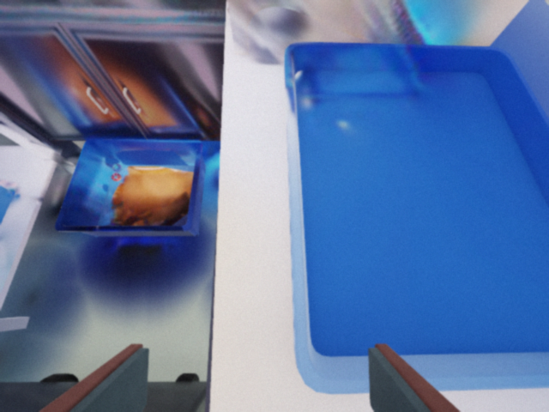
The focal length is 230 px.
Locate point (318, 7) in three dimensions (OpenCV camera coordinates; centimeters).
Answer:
(5.3, -23.7, 27.4)

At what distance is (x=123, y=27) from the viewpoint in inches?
20.79

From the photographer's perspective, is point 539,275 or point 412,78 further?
point 412,78

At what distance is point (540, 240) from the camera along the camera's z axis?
0.231 meters

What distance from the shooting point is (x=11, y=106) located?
734 mm

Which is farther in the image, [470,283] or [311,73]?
[311,73]

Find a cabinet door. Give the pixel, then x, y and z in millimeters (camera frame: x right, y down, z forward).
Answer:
(50, 67), at (-601, -371, 615)

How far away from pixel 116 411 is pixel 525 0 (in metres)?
0.505

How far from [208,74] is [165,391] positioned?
0.792 metres

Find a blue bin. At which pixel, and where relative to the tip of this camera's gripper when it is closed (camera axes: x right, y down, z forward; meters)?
(100, 154), offset (-0.698, -0.268, 0.834)

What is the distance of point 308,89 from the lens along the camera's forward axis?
299 mm

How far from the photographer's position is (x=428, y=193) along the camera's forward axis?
0.247 metres

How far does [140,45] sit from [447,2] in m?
0.631

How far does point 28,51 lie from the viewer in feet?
1.882

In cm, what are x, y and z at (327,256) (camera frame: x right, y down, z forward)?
(5.1, 4.8, 22.0)

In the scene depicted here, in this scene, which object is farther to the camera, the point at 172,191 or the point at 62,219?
the point at 172,191

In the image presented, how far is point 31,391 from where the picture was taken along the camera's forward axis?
1.653 ft

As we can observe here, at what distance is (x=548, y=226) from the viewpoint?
0.237m

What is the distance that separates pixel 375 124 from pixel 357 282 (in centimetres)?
19.1
